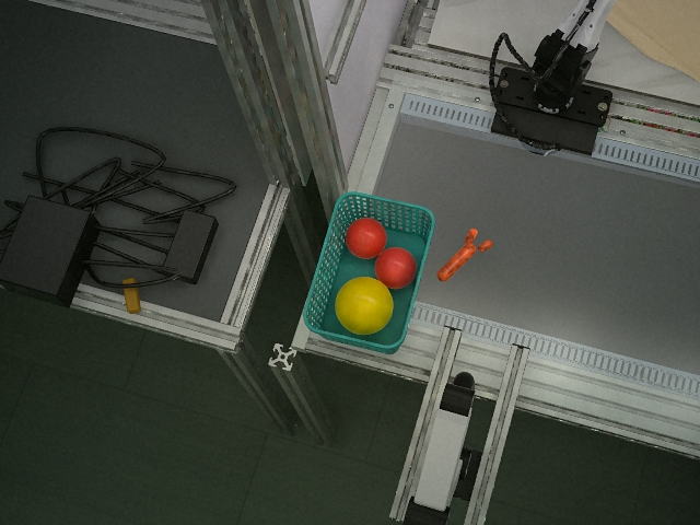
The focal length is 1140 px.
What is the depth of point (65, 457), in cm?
266.4
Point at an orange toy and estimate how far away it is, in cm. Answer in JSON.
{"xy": [466, 248], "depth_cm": 192.5}
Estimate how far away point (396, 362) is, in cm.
190.4
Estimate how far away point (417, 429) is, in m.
1.825
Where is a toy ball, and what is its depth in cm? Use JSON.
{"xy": [366, 302], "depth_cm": 183.0}
